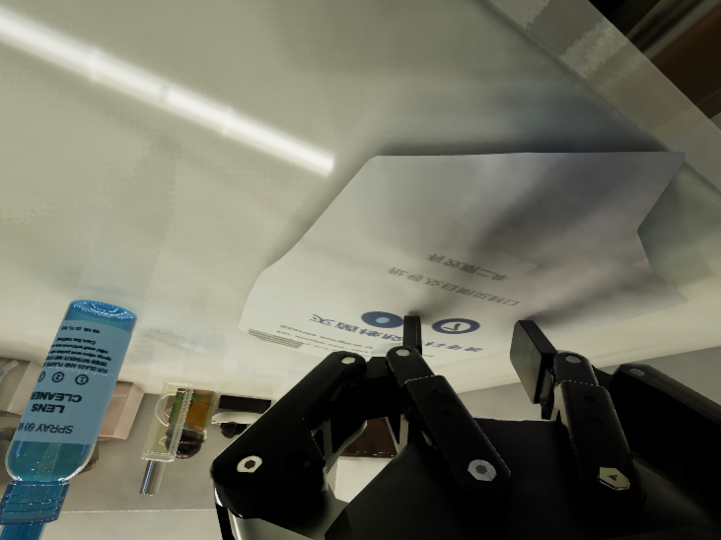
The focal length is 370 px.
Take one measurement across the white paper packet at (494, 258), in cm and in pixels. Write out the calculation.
True size ~ 12.0 cm
Endpoints: (274, 263), (646, 255)
Size in pixels = sqrt((646 - 274)**2 + (263 - 255)**2) = 372 px
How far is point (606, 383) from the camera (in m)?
0.121
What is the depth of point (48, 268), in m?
0.161
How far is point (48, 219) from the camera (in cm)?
12.5
